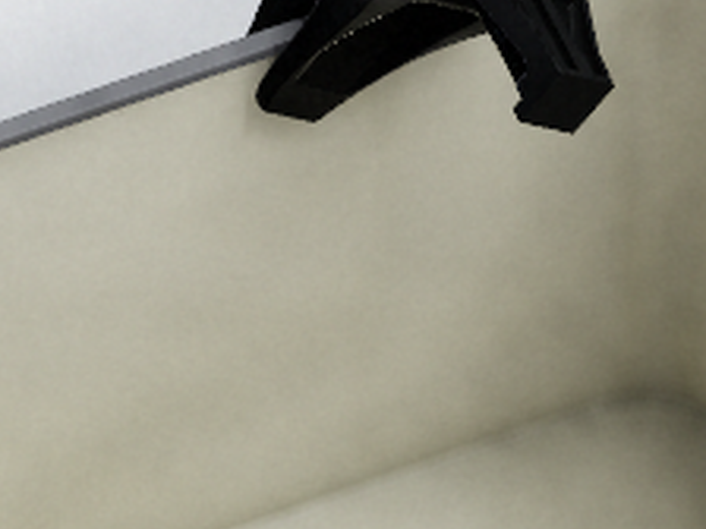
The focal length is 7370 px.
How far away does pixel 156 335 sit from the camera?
2.069 meters

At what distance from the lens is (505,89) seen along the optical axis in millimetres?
2045

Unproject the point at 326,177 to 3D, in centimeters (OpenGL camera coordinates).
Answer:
(-0.7, 2.4, -204.5)

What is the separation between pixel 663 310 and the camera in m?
2.137

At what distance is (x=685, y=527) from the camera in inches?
84.44

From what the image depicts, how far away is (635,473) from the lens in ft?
7.073

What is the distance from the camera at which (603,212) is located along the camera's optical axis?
2102mm

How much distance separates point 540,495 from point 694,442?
0.160 ft

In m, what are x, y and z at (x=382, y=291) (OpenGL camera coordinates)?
(0.008, -0.008, -2.092)

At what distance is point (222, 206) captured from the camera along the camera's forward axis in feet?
6.684

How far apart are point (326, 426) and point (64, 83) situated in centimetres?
21.8

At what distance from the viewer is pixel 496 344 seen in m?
2.130

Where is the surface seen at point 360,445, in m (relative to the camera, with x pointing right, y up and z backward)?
(0.002, -0.053, -2.142)

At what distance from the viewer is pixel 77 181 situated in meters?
2.006
